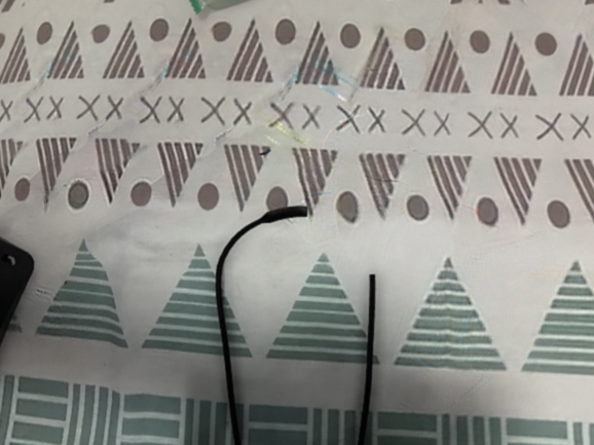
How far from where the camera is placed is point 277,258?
0.761 feet

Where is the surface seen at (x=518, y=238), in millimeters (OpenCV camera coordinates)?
(142, 11, 233)

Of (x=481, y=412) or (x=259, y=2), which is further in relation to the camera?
(x=259, y=2)

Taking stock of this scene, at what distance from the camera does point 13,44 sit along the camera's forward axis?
27.2 cm

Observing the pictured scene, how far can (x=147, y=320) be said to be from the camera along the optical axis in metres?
0.231

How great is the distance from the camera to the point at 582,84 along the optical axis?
0.814 feet

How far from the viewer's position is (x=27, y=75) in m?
0.263

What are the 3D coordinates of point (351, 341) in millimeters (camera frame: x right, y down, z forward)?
(35, 77, 229)

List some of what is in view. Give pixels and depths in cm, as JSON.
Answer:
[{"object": "black cord", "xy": [301, 209], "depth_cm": 23.0}]

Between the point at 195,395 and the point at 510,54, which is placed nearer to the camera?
the point at 195,395

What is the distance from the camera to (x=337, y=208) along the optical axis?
0.769 feet

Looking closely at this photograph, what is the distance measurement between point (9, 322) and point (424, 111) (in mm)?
318

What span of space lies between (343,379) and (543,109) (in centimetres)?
22.3

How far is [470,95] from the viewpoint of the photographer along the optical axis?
0.818ft

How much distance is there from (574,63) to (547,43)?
22 mm

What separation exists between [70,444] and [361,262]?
225 mm

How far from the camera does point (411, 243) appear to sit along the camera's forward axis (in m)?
0.230
